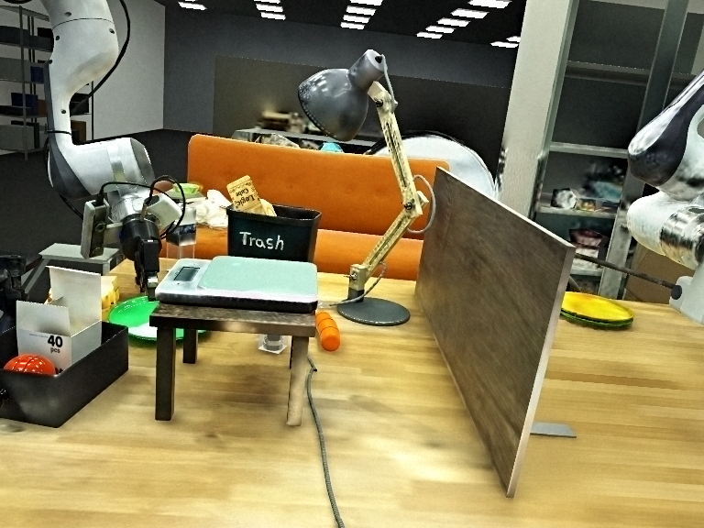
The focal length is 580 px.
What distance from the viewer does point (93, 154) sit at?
1082mm

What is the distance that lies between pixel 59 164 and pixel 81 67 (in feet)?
0.604

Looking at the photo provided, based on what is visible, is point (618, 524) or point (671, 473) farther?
point (671, 473)

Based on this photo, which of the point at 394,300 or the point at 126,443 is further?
the point at 394,300

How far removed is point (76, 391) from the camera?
0.704m

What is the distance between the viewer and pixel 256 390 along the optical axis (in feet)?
2.684

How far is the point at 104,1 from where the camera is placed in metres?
1.085

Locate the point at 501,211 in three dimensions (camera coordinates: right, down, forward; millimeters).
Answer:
(202, -71, 779)

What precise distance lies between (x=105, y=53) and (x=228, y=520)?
2.925 feet

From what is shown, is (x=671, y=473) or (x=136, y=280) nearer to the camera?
(x=671, y=473)

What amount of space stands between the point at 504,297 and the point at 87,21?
0.891 meters

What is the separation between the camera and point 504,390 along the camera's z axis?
68.8 cm

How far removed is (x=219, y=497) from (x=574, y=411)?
537mm

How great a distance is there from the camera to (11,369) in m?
0.694

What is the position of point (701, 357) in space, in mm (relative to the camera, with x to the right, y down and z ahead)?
(683, 183, 1127)

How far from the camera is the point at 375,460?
68.6 cm

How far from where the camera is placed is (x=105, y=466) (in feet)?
2.046
